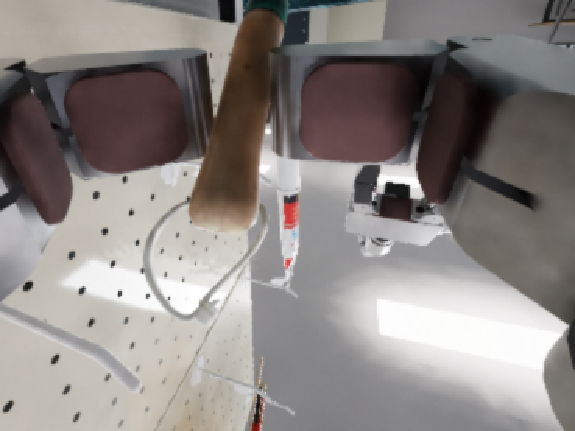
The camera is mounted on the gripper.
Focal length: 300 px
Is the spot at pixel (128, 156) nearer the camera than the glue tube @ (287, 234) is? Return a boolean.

True

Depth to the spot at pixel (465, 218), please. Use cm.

I'd estimate 6.8 cm.

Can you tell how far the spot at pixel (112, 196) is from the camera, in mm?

Around 212 mm.

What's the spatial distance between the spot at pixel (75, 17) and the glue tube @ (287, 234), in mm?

I'd say 362 mm.

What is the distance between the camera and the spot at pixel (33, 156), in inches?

About 2.3 in from the camera.

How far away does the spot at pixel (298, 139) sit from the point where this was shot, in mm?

It's 96 mm away.

